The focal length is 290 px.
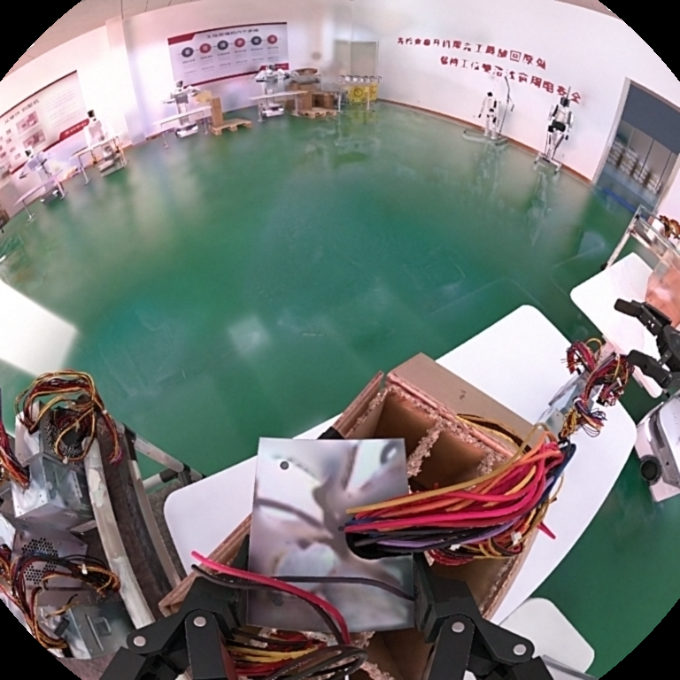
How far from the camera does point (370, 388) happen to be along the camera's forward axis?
0.350 m

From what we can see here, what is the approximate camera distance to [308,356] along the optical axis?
1.385 meters

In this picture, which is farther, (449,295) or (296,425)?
(449,295)

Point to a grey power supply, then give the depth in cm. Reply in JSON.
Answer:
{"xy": [346, 521], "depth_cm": 9.9}

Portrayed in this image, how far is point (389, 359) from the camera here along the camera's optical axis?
137.7 cm

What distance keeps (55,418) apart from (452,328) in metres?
1.599

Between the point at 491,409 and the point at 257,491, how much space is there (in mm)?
373

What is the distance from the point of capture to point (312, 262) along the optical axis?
1809mm

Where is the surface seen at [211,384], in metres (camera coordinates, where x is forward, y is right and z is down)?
(1.283, -0.606, 0.210)

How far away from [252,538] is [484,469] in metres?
0.294

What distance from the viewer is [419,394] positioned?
13.55 inches

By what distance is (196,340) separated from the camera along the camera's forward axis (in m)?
1.438

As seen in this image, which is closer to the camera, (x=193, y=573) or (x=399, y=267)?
(x=193, y=573)

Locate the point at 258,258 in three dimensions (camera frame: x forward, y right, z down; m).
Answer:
(1.847, -0.542, -0.542)

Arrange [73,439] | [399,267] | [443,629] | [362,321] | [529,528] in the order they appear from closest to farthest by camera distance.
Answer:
[443,629] → [529,528] → [73,439] → [362,321] → [399,267]

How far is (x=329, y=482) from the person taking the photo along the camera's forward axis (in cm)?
10.9

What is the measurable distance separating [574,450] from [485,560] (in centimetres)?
25.2

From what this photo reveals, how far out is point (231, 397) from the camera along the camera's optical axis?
124.8 cm
